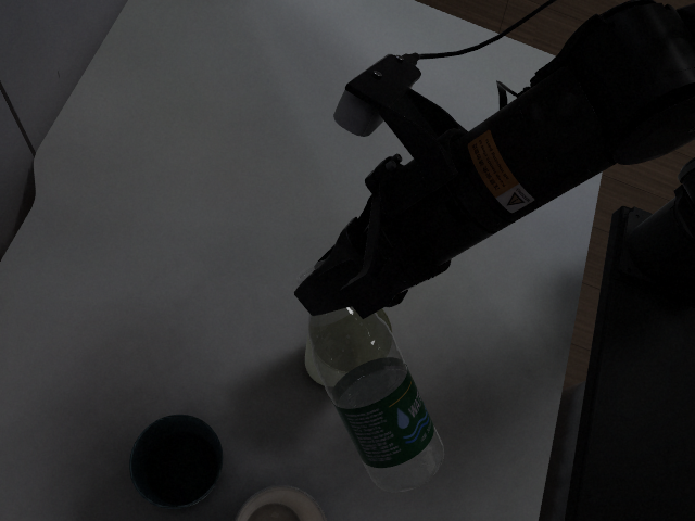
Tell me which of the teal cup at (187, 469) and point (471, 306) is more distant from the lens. point (471, 306)
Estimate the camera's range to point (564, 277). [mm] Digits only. 761
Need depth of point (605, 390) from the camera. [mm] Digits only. 675
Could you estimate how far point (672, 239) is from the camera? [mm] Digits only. 658
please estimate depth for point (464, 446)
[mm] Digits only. 670
